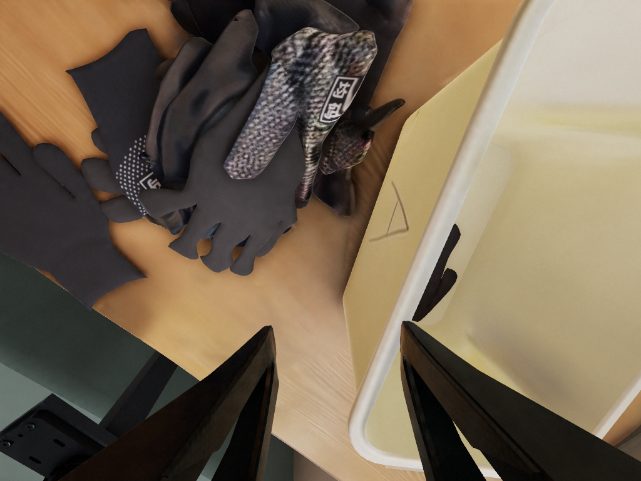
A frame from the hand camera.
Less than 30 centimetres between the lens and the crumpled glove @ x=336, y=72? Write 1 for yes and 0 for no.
1
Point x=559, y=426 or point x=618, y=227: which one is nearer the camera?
point x=559, y=426
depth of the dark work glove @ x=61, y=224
23.2 centimetres
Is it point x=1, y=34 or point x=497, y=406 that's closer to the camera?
point x=497, y=406
